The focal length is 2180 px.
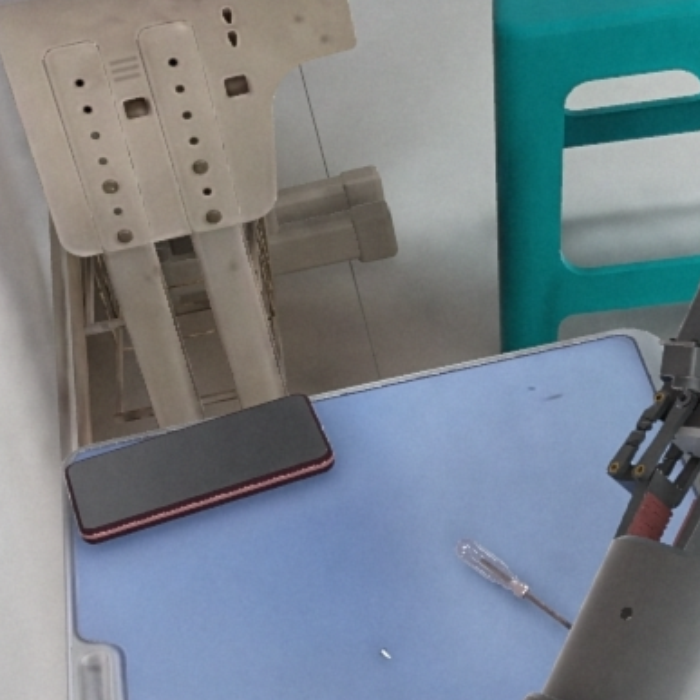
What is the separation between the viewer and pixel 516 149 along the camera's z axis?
7.967 feet

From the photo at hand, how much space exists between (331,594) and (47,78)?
3.120 ft

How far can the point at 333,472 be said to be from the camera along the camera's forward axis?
53.11 inches

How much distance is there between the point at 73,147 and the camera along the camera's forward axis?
2118 millimetres

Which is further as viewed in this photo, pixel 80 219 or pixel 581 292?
pixel 581 292

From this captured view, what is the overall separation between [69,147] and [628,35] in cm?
63.0

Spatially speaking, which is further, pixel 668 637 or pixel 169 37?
pixel 169 37

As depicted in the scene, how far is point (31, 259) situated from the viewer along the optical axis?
8.283 ft

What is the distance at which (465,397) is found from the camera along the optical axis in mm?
1387

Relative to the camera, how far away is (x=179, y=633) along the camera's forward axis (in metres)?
1.26

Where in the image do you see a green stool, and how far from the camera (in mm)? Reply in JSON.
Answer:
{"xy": [543, 44], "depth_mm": 2361}

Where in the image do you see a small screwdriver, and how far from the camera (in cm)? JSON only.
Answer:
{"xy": [463, 552], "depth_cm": 125.3}

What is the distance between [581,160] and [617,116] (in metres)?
0.20

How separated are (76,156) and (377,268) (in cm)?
79.2

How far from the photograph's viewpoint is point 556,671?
0.56 meters

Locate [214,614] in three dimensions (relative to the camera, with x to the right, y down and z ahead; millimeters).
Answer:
(-79, 154, 1264)

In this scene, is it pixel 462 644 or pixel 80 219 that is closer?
pixel 462 644

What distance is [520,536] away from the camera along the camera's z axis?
1273 mm

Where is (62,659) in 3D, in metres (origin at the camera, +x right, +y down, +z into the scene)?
(-0.275, 0.296, 2.066)
